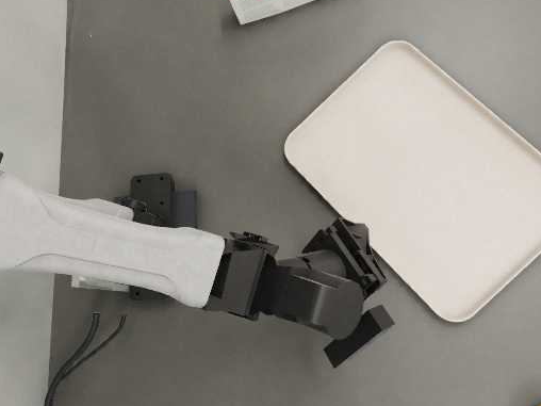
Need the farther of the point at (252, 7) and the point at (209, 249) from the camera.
The point at (252, 7), by depth.

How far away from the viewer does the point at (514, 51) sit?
Its depth is about 24.6in.

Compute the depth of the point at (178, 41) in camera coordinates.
That's 29.8in.

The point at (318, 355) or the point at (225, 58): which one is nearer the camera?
The nearer one is the point at (318, 355).

